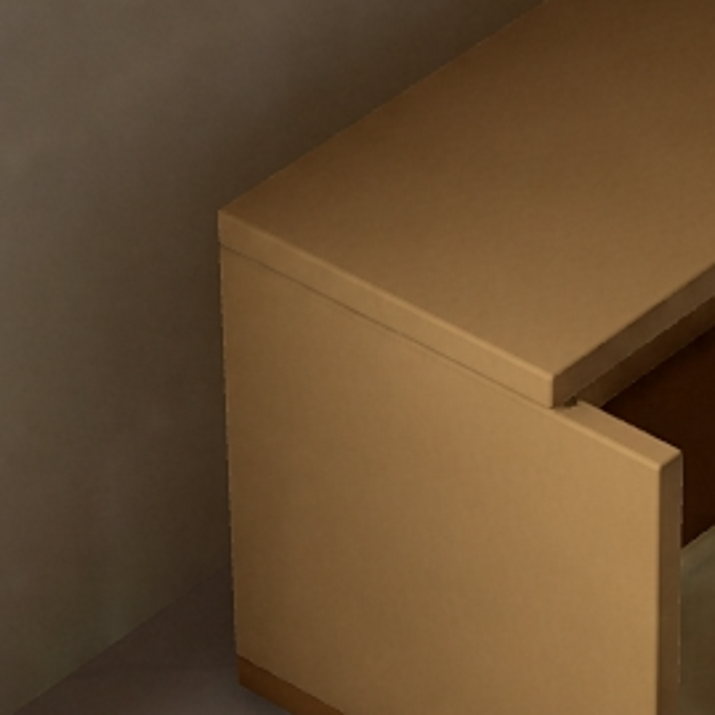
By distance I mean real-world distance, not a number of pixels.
What's the spatial distance between the point at (482, 463) and the point at (479, 253)?
Answer:
0.05m
what is distance of the point at (641, 681) to the camera
Answer:
About 1.46m from the camera.
Estimate the real-world distance between the point at (182, 663) and the point at (304, 317).
Answer:
My estimate is 0.15m.
Please give distance of the point at (641, 681) from the point at (564, 604).
Answer:
Best guess: 0.03m.
